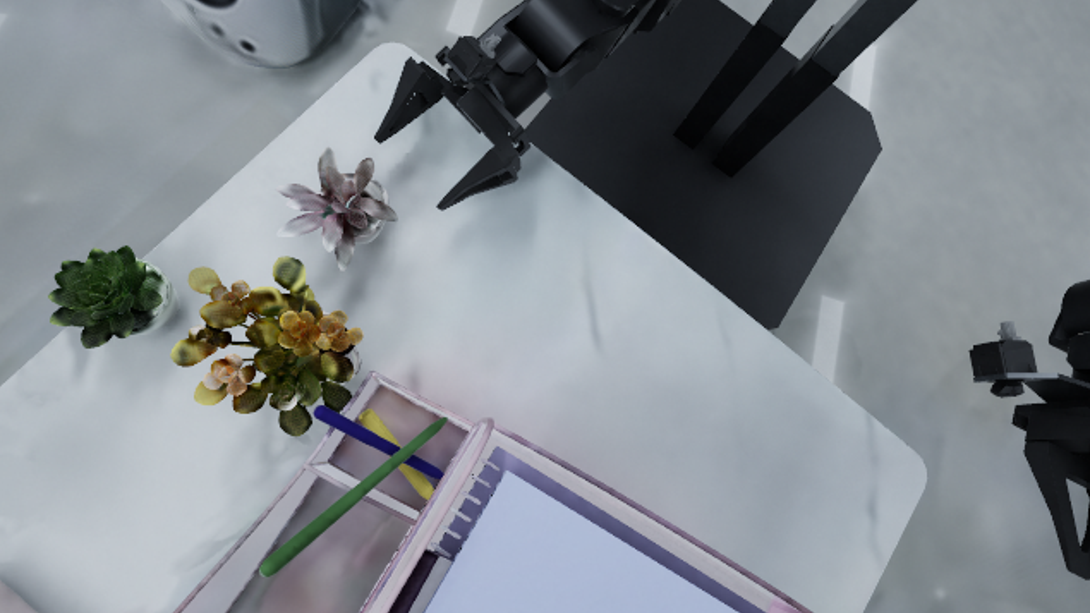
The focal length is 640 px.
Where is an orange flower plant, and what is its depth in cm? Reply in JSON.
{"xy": [296, 344], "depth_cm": 44.4}
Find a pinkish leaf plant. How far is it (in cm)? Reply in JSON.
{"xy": [347, 220], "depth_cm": 53.3}
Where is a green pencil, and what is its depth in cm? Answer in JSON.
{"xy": [275, 565], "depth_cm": 35.2}
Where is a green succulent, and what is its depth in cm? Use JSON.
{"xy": [150, 299], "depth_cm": 49.1}
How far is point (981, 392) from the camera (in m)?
1.534
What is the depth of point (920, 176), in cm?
166.6
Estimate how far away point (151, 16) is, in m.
1.385
